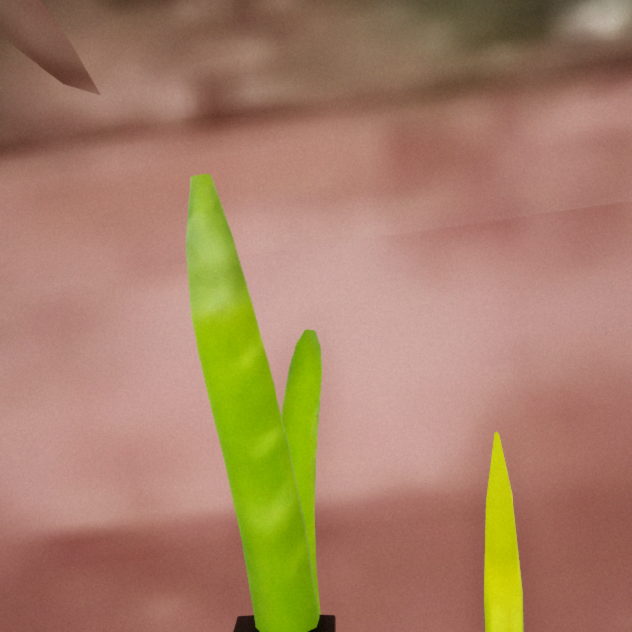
The long green pepper at <267, 554> is how far from the camera? In cm, please. Number only.
13.7
Work out how far the spot at <285, 481> is from the camera's viewpoint. In cm, please. Number only.
13.8
i need the depth for the spot at <197, 315>
In cm, please. Number only.
13.5
Based on this photo, what's the distance between the long green pepper at <267, 554> and the spot at <226, 372>? In cm, please. Number only.
3.5
Determine whether the spot at <488, 529> or the spot at <209, 324> is closer to the camera.
spot at <209, 324>
